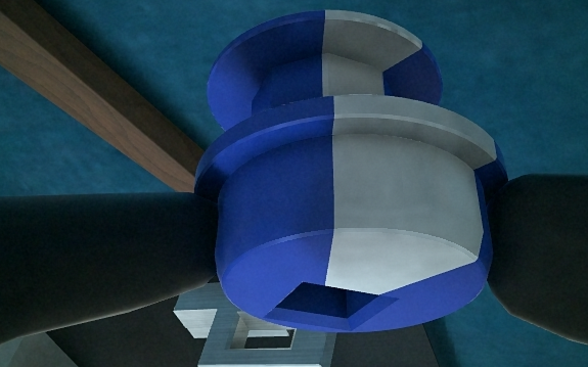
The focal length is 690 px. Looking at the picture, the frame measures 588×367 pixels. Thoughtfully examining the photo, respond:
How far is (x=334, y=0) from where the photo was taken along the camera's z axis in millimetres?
143

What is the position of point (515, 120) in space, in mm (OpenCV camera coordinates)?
(49, -14, 154)

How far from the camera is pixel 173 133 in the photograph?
0.17 metres

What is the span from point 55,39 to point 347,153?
107 millimetres

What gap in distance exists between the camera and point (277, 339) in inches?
8.66

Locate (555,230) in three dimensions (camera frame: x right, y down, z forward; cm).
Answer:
(2.8, 0.5, 7.3)

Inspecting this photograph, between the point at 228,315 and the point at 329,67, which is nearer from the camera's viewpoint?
the point at 329,67

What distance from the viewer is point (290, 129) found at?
73 millimetres

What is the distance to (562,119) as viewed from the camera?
15.1cm

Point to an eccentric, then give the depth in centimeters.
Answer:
(314, 248), 7.2 centimeters

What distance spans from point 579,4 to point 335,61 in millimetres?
64

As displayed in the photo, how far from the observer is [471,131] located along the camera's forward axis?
75 mm

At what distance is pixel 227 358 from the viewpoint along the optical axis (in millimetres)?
183

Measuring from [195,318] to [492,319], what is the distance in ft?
0.29

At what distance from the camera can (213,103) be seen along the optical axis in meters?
0.10

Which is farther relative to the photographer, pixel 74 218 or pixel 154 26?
pixel 154 26

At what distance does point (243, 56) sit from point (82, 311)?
4.3 cm

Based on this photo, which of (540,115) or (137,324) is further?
(137,324)
